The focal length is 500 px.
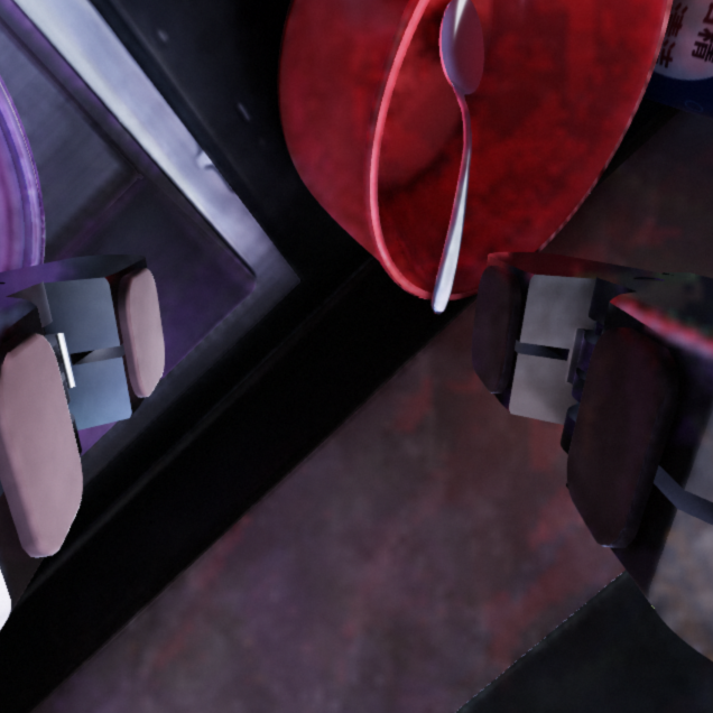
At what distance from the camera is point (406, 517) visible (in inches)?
11.57

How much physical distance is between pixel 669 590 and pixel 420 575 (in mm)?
235

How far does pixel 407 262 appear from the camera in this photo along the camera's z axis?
0.307 metres

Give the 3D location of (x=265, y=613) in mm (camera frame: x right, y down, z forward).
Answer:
(-59, 165, 294)

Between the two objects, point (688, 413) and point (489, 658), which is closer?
point (688, 413)

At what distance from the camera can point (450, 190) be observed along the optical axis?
14.15 inches

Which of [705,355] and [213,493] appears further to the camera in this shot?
[213,493]

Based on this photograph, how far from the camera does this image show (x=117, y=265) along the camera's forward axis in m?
0.124

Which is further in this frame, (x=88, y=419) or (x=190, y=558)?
(x=190, y=558)

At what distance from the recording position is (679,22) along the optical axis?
0.913 ft

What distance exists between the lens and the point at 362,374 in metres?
0.341

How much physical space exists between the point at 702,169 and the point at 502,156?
0.118 metres

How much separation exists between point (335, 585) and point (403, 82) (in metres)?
0.301

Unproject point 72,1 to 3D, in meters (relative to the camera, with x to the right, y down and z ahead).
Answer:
(-0.112, -0.136, 0.207)

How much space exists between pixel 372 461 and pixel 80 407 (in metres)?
0.232

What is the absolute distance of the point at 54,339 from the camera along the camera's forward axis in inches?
3.84

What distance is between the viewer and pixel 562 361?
0.115 metres
